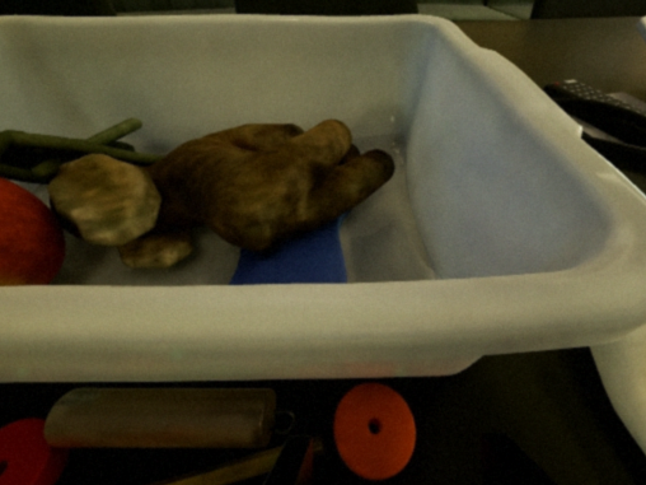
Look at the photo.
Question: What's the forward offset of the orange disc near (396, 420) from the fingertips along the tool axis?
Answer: 3.8cm.

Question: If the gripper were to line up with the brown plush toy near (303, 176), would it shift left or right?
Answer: Left.

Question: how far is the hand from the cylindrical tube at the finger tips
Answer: 7.7cm.

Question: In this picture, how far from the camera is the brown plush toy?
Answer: 15.1cm.

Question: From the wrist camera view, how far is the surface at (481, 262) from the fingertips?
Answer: 8.9cm.

